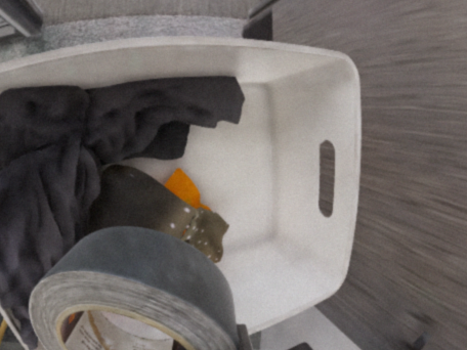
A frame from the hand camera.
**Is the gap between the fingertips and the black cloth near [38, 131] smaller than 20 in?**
yes

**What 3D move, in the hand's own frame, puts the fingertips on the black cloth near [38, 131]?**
left: 6.3 in, up: 5.6 in and forward: 1.6 in

